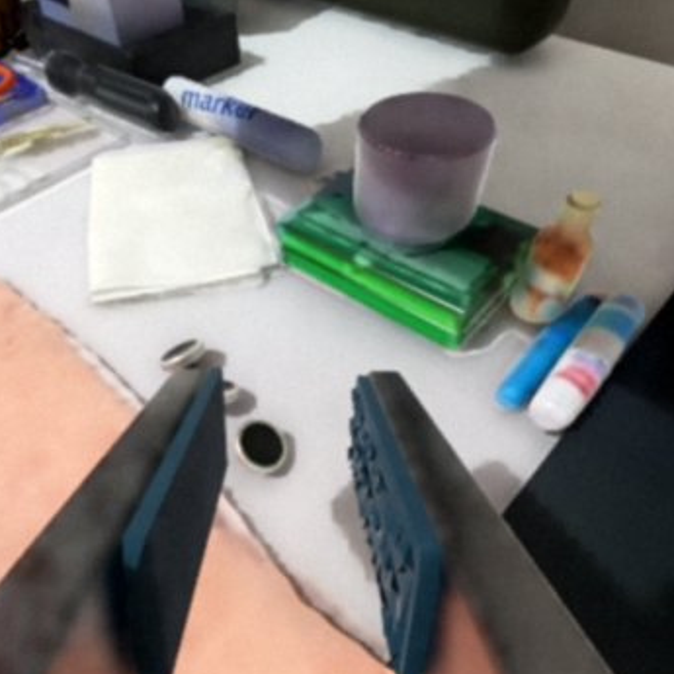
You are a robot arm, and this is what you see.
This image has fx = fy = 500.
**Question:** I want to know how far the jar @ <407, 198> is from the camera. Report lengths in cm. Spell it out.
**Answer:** eighteen centimetres

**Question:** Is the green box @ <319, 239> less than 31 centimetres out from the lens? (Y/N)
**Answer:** Y

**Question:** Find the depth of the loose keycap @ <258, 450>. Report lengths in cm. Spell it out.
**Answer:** fourteen centimetres

